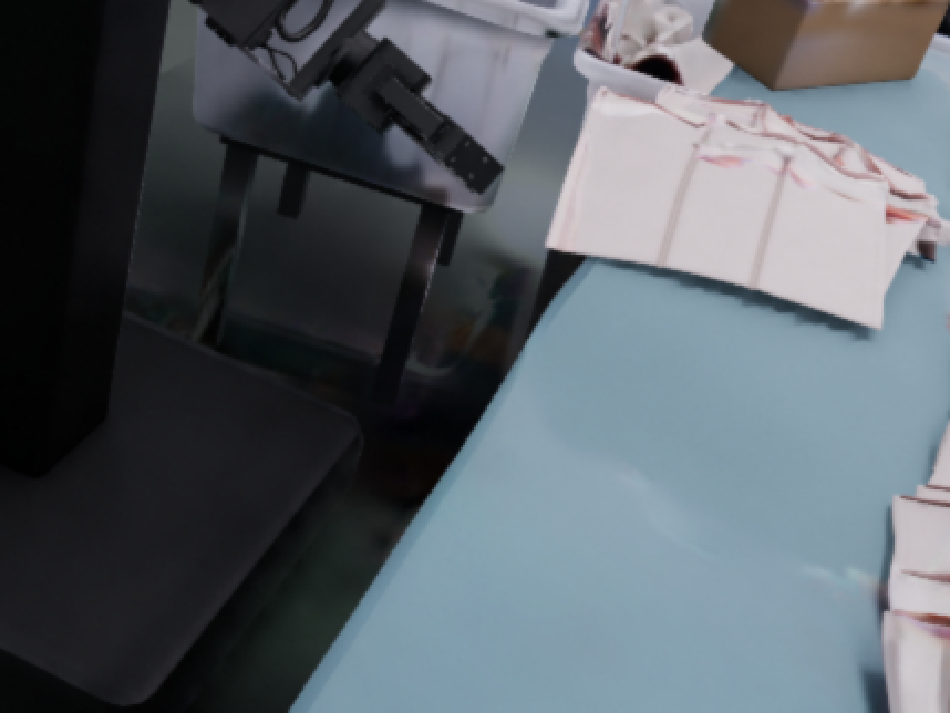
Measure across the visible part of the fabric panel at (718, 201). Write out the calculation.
True size ≈ 29.5 cm
Edge pixels: (569, 165), (885, 243)
Size in pixels = sqrt((885 - 569)^2 + (243 - 165)^2) = 325 px
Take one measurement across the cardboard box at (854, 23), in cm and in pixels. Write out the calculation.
True size ≈ 30.3 cm
Edge pixels: (706, 23), (941, 23)
Size in pixels = 941 - 706 = 235 px
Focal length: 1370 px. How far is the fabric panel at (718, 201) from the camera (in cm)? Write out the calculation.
Depth = focal length * true size / size in pixels = 1370 * 29.5 / 325 = 124.4 cm
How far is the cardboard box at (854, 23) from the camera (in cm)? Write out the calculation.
Depth = focal length * true size / size in pixels = 1370 * 30.3 / 235 = 176.6 cm
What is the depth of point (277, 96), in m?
1.912
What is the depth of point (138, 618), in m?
1.472
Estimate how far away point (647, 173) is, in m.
1.237
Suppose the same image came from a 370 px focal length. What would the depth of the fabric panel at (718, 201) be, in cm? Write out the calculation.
Depth = focal length * true size / size in pixels = 370 * 29.5 / 325 = 33.6 cm
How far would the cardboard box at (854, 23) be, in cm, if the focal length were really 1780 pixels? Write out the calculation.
Depth = focal length * true size / size in pixels = 1780 * 30.3 / 235 = 229.5 cm
